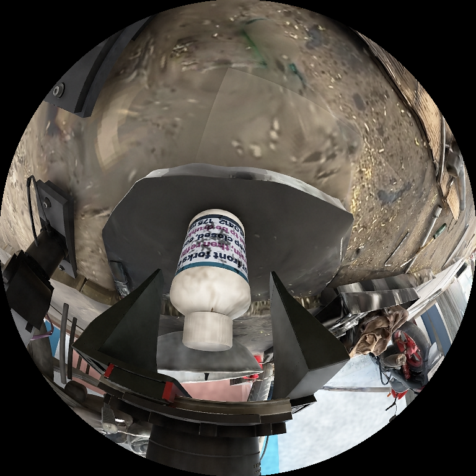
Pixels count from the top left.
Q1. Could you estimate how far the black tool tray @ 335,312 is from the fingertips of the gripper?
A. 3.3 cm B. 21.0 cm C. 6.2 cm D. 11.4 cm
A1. B

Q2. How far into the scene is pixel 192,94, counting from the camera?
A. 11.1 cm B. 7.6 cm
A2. A

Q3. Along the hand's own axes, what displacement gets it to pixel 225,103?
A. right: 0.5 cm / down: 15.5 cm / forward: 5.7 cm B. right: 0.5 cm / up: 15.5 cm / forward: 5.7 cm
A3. B

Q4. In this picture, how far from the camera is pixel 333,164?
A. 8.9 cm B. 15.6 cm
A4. B

